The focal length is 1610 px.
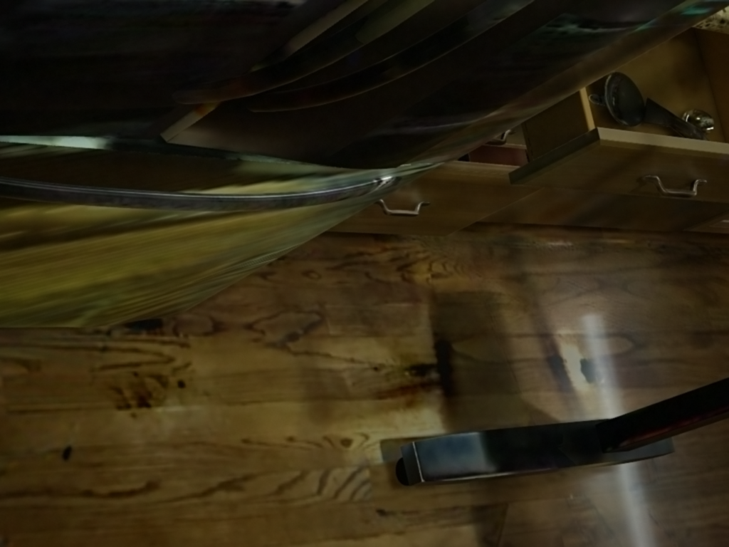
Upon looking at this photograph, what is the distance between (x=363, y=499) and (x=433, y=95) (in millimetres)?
1093

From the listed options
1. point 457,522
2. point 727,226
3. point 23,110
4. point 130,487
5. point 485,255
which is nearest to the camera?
point 23,110

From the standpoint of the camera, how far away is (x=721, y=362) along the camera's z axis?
339.2cm

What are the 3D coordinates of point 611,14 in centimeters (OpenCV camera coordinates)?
(24.6, -25.7, 159.9)

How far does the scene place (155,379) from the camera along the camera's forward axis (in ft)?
8.102

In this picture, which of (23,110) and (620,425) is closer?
(23,110)

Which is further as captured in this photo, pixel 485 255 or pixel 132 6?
pixel 485 255

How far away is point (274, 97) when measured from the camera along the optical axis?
1.629 metres

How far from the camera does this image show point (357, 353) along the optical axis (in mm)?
2750

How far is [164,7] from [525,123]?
751mm

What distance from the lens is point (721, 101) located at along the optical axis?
2.328 metres

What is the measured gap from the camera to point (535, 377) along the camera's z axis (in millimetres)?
3013

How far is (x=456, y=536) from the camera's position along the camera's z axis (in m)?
2.760

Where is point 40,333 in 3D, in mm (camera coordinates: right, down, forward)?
(-475, 88, 2367)

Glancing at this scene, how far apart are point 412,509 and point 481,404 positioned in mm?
278

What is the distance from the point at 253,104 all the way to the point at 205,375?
94.6 centimetres

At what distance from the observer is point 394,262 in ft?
9.434
